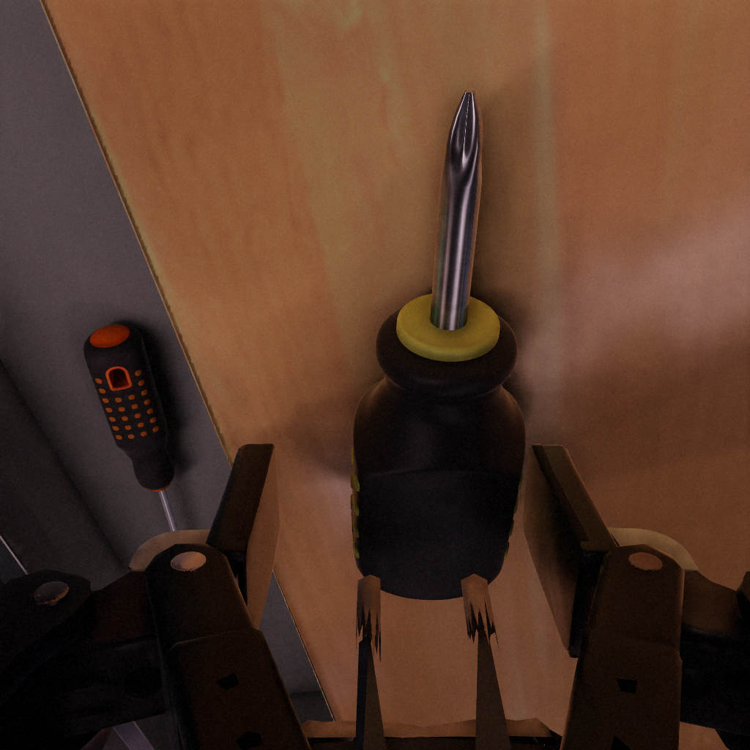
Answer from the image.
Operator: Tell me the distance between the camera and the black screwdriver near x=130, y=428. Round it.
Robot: Roughly 42 centimeters
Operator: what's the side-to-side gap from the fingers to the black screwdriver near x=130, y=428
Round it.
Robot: Left by 13 centimeters
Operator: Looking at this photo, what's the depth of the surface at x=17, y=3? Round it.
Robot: Roughly 32 centimeters
